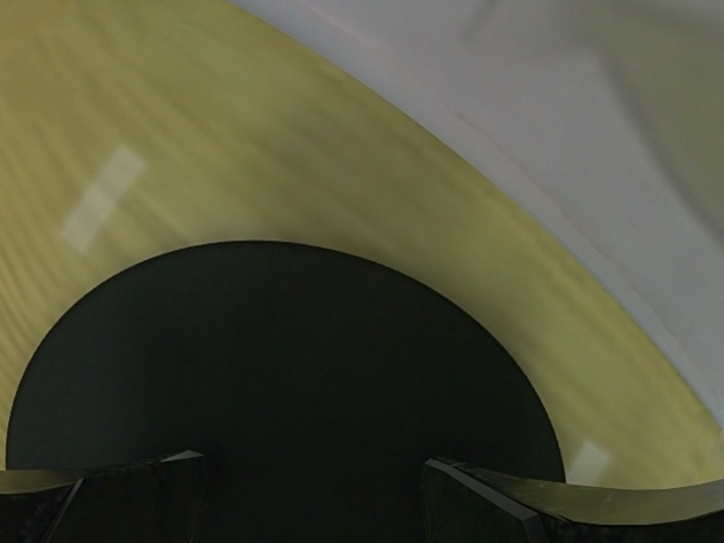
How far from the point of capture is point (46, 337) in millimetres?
95

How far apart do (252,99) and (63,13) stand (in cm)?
10.6

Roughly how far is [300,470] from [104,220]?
0.090 metres

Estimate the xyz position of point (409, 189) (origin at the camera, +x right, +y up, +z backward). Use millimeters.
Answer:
(13, 22, -111)

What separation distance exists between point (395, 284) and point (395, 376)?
2.3 cm

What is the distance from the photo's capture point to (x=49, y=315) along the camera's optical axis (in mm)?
99

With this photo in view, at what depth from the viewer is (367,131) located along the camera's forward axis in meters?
0.112

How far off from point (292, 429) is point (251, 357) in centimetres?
2.1

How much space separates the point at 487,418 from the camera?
0.327ft

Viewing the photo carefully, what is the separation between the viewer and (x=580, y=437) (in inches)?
4.11

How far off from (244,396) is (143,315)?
0.035m

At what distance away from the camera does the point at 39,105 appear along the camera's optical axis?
0.352ft

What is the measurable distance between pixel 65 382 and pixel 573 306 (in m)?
0.150

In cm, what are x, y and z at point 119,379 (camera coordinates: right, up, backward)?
(-6.6, -3.0, -9.6)

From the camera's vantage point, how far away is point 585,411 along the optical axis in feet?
0.346

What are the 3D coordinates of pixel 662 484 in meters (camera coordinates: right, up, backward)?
(0.107, -0.074, -0.104)

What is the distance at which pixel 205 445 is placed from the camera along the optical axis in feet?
0.313

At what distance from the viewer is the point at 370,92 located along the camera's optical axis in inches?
4.50
